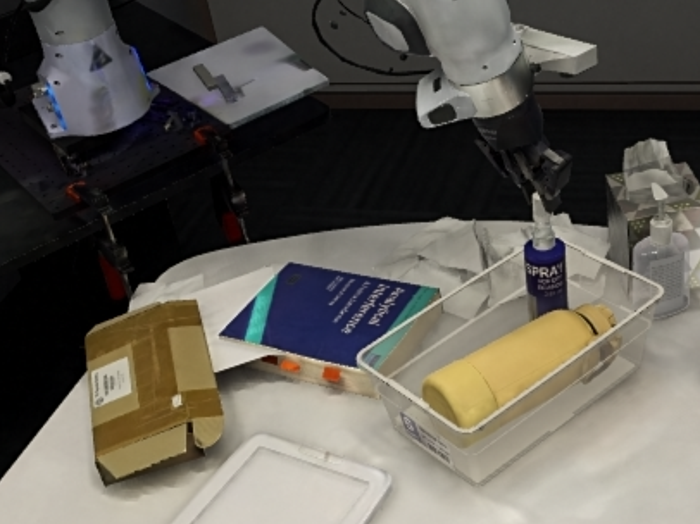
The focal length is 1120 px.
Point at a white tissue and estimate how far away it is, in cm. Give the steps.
Position in the image: (637, 171)
Edge pixels: (624, 178), (673, 164)
Size in pixels = √((673 - 624)² + (178 - 164)²) = 51 px
Physical size ≈ 6.5 cm
Depth = focal length · physical size / size in pixels = 1120 · 6.5 / 51 = 142.7 cm
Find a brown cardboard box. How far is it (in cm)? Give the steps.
Position in the image: (157, 364)
Edge pixels: (89, 404), (213, 375)
Size in pixels = √((213 - 89)² + (404 - 375)²) = 127 px
Physical size ≈ 15.9 cm
Depth = focal length · physical size / size in pixels = 1120 · 15.9 / 127 = 140.2 cm
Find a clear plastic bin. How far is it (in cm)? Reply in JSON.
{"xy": [556, 395], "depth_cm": 126.6}
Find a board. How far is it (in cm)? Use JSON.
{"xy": [256, 71], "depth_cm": 187.7}
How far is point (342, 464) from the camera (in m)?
1.306
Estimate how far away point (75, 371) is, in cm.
273.1
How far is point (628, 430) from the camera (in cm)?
130.4
